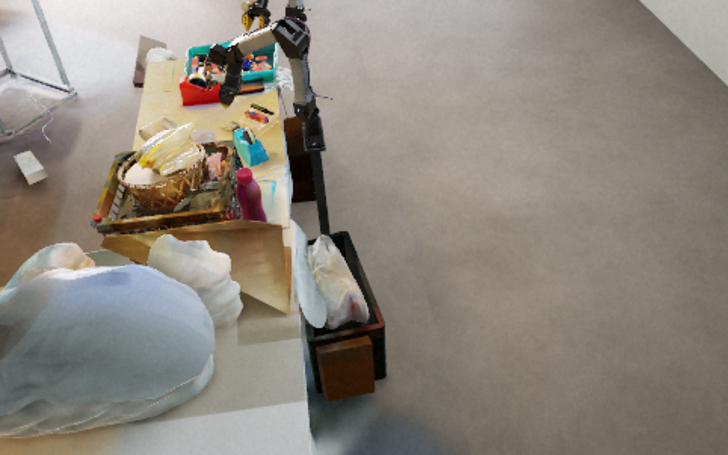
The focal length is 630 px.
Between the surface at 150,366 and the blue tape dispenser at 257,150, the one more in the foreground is the surface at 150,366.
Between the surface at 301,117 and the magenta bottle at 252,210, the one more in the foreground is the magenta bottle at 252,210.
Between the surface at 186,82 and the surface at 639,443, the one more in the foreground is the surface at 639,443.
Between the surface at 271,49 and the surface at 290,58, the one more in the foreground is the surface at 290,58.
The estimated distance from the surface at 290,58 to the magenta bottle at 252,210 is 0.58 m.
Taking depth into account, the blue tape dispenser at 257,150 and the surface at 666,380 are 1.77 m apart.
